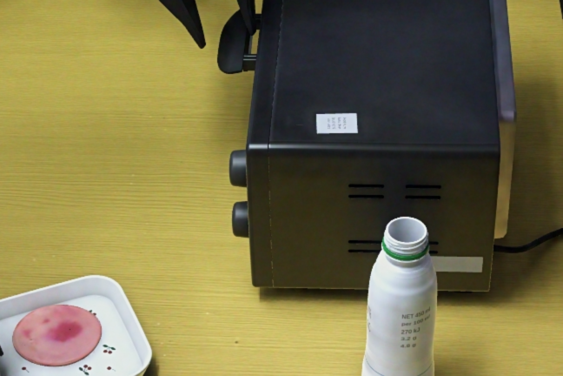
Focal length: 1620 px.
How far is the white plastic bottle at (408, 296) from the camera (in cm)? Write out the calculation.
Real span ≈ 5.9 cm
Opposite edges: (368, 295), (437, 298)
Apparent span = sqrt((437 - 368)^2 + (298 - 295)^2) = 69 px
Depth = focal length * real span / apparent span = 1620 * 5.9 / 69 = 138.5 cm
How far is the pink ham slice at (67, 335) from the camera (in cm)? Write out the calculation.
Real span ≈ 8.5 cm
Opposite edges: (13, 335), (101, 335)
Apparent span = 101 - 13 = 88 px
Depth = focal length * real span / apparent span = 1620 * 8.5 / 88 = 156.5 cm
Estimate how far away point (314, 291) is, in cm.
160.5
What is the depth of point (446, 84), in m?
1.527
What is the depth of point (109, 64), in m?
1.908
